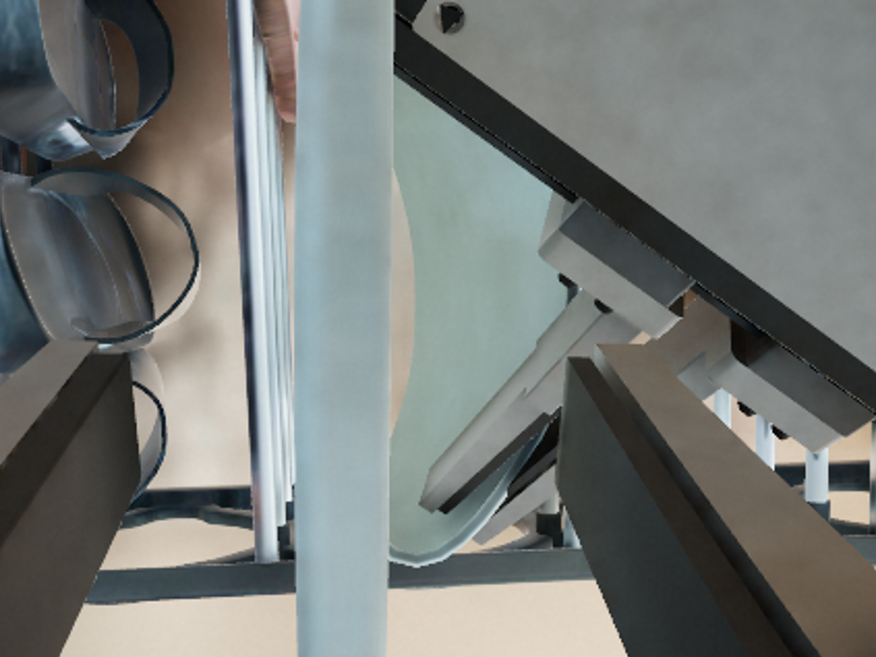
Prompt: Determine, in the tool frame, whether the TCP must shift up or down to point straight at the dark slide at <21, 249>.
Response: down

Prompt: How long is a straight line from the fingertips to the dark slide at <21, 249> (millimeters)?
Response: 372 millimetres

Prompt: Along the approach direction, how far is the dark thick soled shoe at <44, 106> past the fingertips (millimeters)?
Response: 386 millimetres

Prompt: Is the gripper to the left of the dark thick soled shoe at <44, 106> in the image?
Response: no

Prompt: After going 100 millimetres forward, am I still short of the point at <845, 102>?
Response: no

